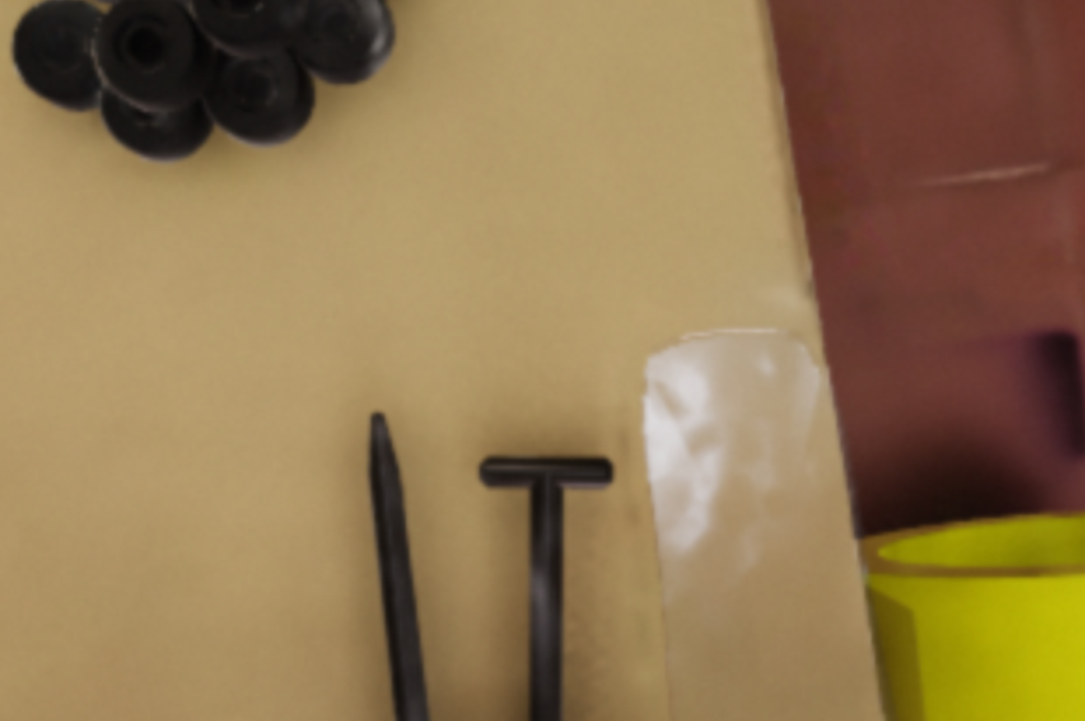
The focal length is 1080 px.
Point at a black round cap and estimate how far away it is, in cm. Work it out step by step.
Location: (365, 22)
Edges: (301, 26), (394, 26)
Apparent span = 394 - 301 = 93 px
True span ≈ 1.3 cm
Depth = focal length * true span / apparent span = 1080 * 1.3 / 93 = 15.1 cm
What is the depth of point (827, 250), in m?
1.088
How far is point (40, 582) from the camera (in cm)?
16.2
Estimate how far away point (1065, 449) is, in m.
1.084
